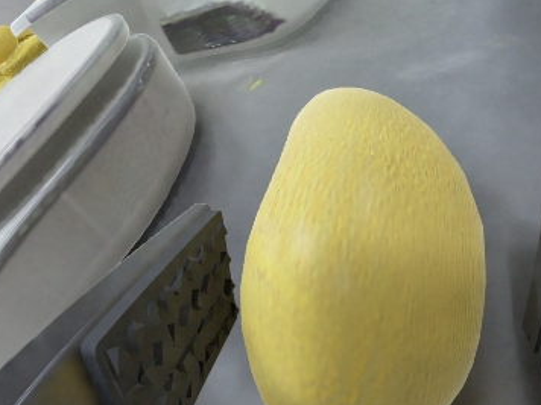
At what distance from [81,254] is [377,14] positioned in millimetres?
165

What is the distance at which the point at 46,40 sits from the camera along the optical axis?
275mm

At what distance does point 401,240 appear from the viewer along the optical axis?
0.05 meters

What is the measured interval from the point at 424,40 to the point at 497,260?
10.7cm

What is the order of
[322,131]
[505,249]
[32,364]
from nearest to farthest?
[32,364]
[322,131]
[505,249]

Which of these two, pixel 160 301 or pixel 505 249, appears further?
pixel 505 249

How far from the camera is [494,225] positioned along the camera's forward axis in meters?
0.09

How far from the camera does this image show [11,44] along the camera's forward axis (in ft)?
1.74

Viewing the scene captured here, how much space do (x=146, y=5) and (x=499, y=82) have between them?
17.7 centimetres

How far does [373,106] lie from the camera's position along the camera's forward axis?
66 millimetres

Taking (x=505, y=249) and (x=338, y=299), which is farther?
(x=505, y=249)

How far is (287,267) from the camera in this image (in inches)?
1.84

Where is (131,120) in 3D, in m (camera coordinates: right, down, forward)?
(-0.047, -0.026, 0.133)

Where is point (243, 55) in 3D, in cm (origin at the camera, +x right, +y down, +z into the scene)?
(-1.6, -7.7, 21.2)

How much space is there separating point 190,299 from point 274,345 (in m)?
0.02

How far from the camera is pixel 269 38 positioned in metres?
0.20

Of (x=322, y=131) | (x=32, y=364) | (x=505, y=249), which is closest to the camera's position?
(x=32, y=364)

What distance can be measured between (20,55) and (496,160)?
2.088 feet

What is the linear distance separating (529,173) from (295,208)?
0.08 metres

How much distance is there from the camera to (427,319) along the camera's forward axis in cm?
4.4

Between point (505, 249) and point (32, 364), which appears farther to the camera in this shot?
point (505, 249)

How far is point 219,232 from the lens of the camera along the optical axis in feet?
0.23

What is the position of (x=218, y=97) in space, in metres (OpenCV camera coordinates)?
(-0.026, -0.048, 0.191)
